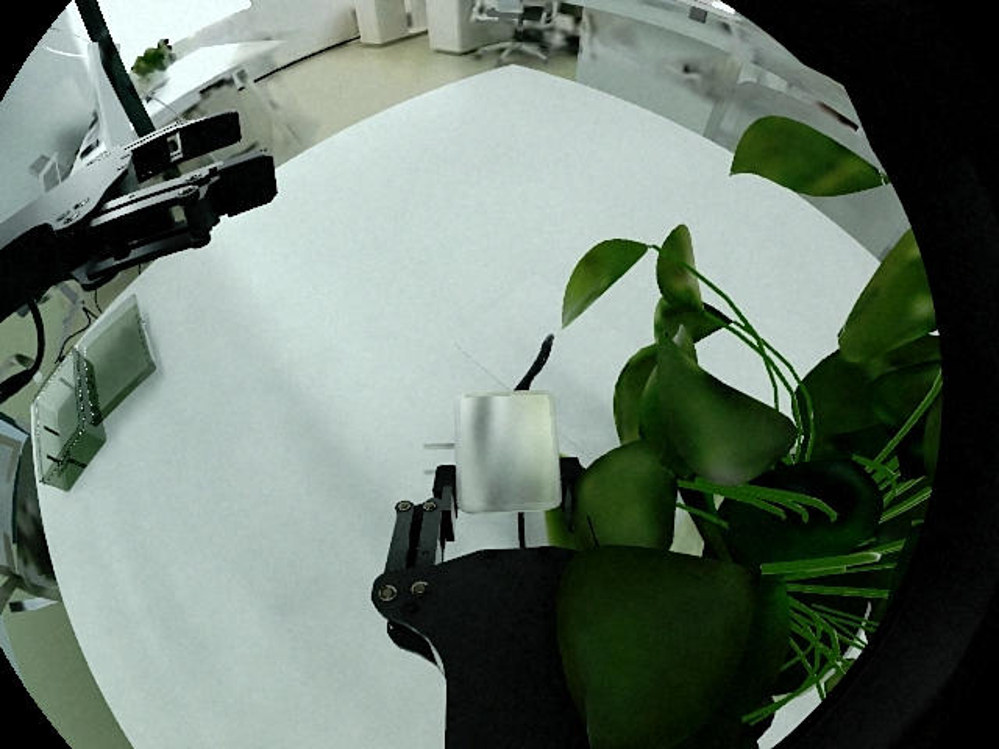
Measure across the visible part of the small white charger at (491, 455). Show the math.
Physical size ≈ 5.4 cm
Edges: (488, 391), (495, 513)
Size in pixels = √((495 - 488)² + (513 - 391)²) = 122 px
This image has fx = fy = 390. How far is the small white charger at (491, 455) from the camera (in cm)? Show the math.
Distance = focal length × physical size / size in pixels = 390 × 5.4 / 122 = 17.3 cm
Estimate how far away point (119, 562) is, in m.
0.23
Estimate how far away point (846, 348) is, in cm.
10.9
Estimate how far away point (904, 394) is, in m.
0.08
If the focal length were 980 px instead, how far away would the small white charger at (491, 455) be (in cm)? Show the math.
Distance = focal length × physical size / size in pixels = 980 × 5.4 / 122 = 43.4 cm
